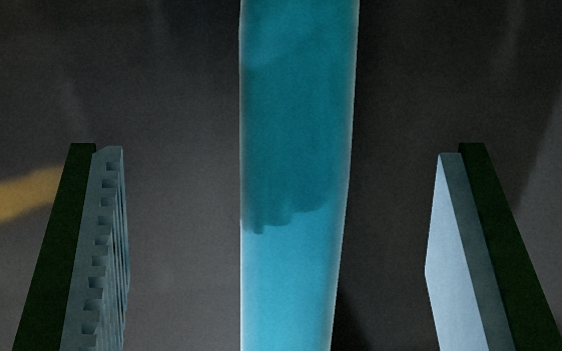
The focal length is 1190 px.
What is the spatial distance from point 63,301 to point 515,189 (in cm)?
10.1

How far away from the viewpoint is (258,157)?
0.15 meters

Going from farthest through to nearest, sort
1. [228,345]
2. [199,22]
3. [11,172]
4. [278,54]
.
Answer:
[228,345] → [11,172] → [199,22] → [278,54]

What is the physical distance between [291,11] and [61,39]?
0.200ft

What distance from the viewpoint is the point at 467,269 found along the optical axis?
0.15 metres

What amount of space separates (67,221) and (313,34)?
4.2 cm

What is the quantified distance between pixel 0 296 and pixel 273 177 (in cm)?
10.4

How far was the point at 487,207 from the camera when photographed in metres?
0.16

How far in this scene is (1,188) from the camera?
21.2cm

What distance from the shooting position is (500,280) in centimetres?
14.6

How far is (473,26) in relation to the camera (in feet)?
0.60

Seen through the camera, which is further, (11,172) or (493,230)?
(11,172)

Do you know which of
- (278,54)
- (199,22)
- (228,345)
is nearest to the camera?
(278,54)

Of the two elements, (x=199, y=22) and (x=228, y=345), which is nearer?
(x=199, y=22)

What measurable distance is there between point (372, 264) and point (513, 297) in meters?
0.09

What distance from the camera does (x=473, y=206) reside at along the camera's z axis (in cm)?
15.9

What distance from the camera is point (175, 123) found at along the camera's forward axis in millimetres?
199

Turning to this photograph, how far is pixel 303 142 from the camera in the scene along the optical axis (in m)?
0.15

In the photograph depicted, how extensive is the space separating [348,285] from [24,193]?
0.07 meters

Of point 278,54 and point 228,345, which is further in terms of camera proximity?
point 228,345

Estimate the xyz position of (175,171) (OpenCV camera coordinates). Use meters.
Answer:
(-0.018, -0.001, 0.209)

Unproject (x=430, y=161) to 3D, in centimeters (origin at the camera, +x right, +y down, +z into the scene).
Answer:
(2.6, -0.2, 20.8)

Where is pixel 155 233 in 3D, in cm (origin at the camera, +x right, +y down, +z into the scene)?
(-2.3, 1.1, 22.3)
